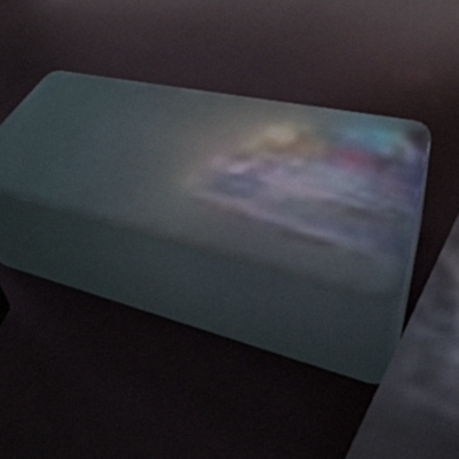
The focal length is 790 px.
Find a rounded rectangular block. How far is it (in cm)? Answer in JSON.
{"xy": [179, 234], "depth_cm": 28.8}
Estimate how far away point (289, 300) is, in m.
0.28
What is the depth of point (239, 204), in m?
0.29
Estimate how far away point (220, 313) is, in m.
0.31
